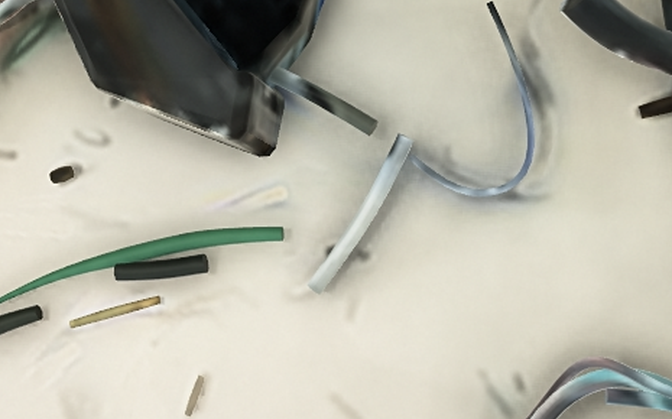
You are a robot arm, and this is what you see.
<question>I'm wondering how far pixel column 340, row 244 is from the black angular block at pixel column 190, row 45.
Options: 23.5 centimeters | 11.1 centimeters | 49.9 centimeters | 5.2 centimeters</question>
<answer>5.2 centimeters</answer>
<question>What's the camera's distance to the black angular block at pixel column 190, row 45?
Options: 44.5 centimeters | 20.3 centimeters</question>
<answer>20.3 centimeters</answer>
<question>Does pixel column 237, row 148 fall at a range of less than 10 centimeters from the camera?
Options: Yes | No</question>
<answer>No</answer>
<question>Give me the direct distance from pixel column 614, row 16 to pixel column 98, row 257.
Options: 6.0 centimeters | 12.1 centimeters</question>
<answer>12.1 centimeters</answer>
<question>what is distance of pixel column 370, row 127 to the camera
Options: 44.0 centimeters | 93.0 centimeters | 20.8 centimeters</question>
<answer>20.8 centimeters</answer>
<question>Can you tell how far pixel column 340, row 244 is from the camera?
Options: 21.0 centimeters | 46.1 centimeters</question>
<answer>21.0 centimeters</answer>
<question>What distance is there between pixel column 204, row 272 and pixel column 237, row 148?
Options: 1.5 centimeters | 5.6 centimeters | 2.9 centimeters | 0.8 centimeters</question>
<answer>2.9 centimeters</answer>
